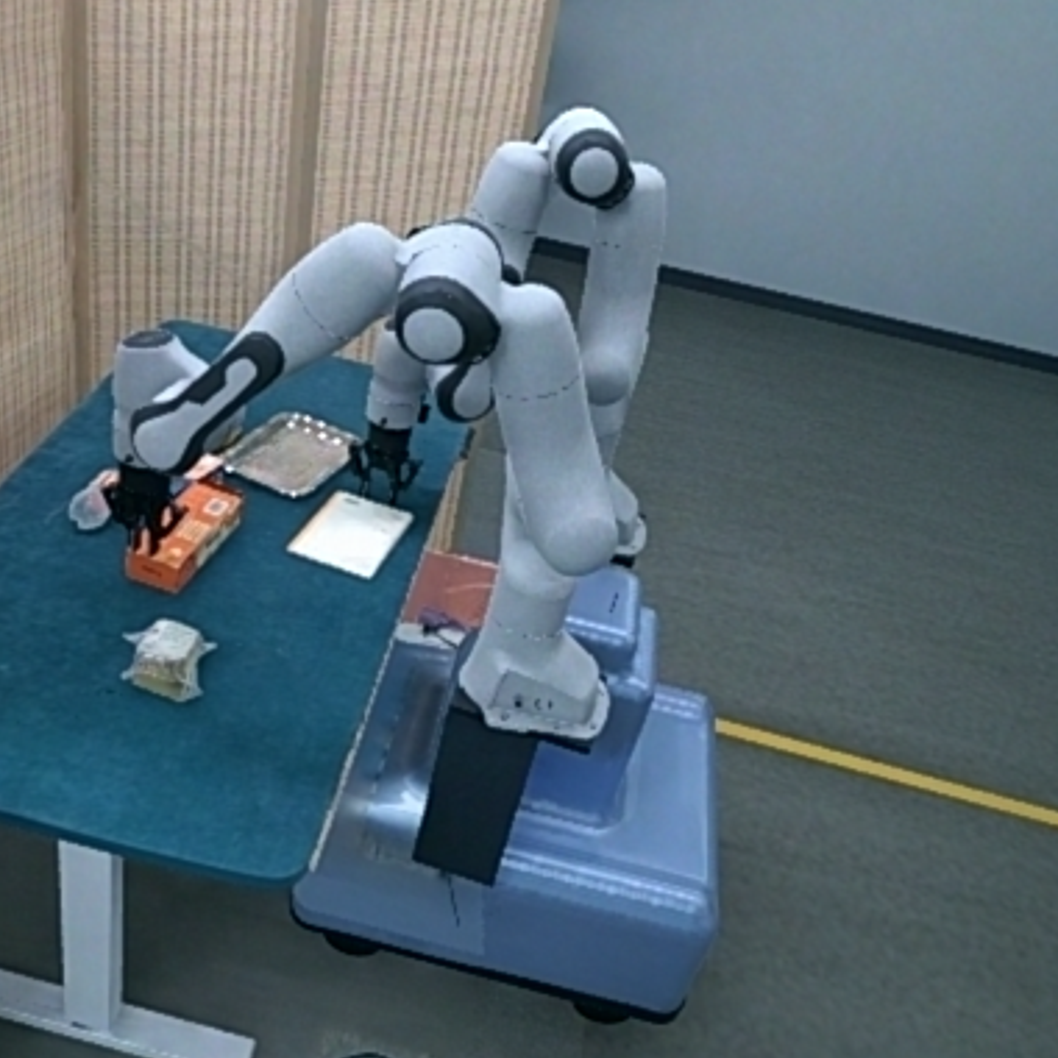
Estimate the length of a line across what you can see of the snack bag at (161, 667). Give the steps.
Actual size: about 10.4 cm
Edges: (153, 693), (176, 623)
Apparent size = sqrt((176 - 153)^2 + (693 - 623)^2) = 74 px
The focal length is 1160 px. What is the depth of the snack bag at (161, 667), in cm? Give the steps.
Depth = focal length * actual size / apparent size = 1160 * 10.4 / 74 = 163.0 cm
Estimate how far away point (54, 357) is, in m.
2.673
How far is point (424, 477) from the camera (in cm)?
217.3
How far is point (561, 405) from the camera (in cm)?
137.6
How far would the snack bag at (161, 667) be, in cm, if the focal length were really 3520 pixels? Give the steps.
Depth = focal length * actual size / apparent size = 3520 * 10.4 / 74 = 494.7 cm
